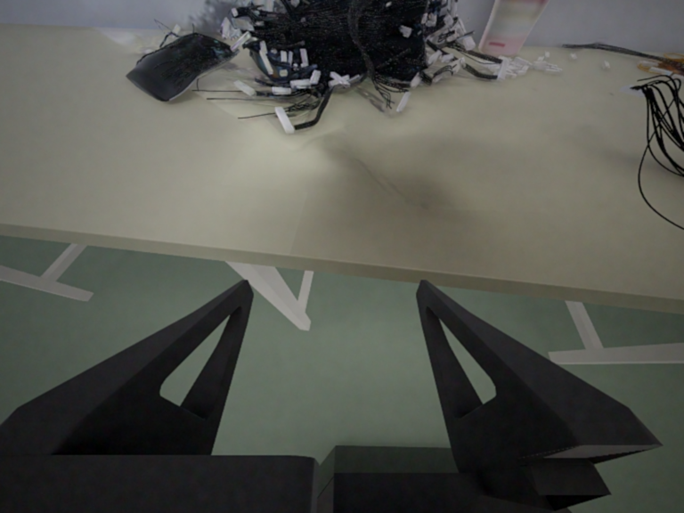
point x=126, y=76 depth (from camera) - 34.5 cm
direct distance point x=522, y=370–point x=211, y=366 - 12.2 cm
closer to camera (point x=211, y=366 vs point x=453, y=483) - point x=453, y=483
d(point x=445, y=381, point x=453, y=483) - 3.2 cm
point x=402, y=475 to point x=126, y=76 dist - 62.1 cm
